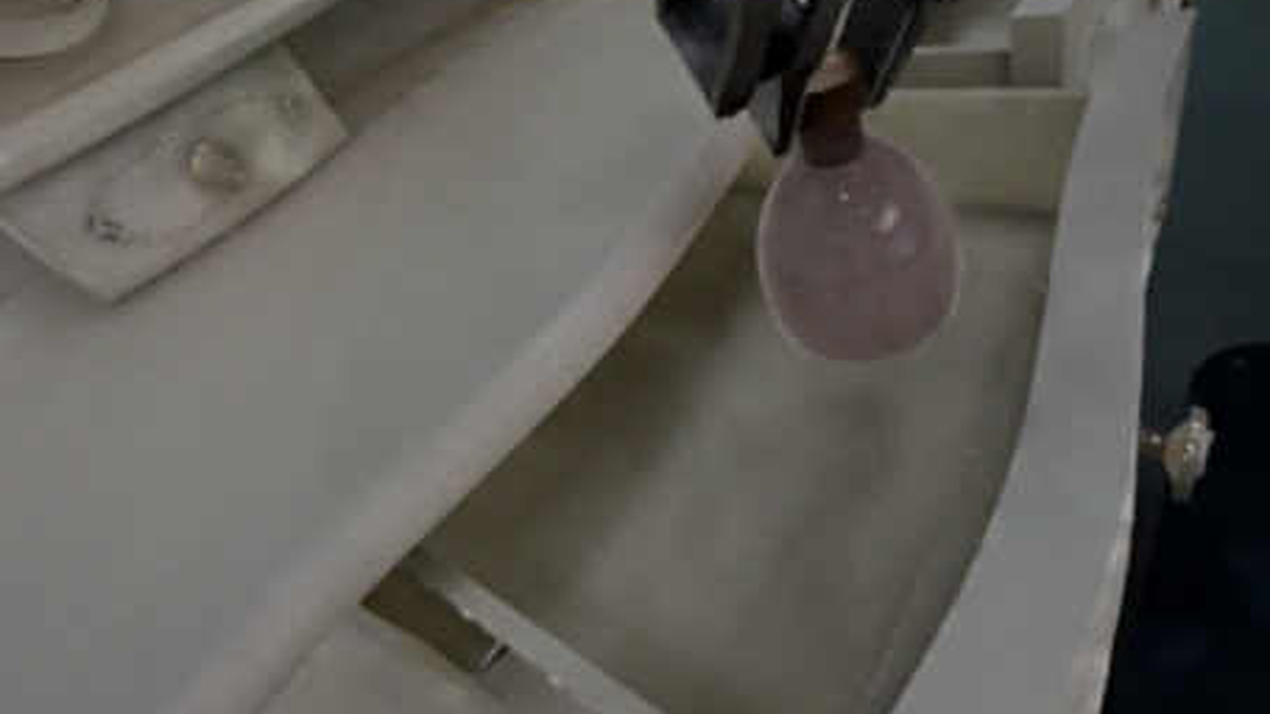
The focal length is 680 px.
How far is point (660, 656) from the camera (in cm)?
29.3
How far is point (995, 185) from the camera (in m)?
0.418
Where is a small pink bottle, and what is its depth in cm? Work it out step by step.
Pixel: (880, 246)
Endpoints: (827, 131), (884, 359)
Apparent span = sqrt((884 - 827)**2 + (359 - 131)**2) = 235 px
True span ~ 8.6 cm
Distance = focal length * true span / apparent span = 680 * 8.6 / 235 = 24.9 cm
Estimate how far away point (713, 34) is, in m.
0.167
